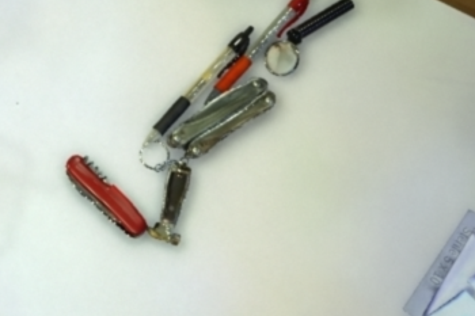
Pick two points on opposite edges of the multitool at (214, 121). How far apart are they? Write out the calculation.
Actual size ≈ 9.7 cm
Opposite edges: (174, 149), (267, 86)
Apparent size = √((267 − 174)² + (149 − 86)²) = 112 px
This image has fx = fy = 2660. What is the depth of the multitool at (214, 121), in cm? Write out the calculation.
Depth = focal length × actual size / apparent size = 2660 × 9.7 / 112 = 230.4 cm
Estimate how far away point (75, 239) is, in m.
2.282
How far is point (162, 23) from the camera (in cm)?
232.1
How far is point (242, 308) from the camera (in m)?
2.278
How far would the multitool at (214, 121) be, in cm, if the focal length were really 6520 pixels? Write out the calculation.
Depth = focal length × actual size / apparent size = 6520 × 9.7 / 112 = 564.7 cm
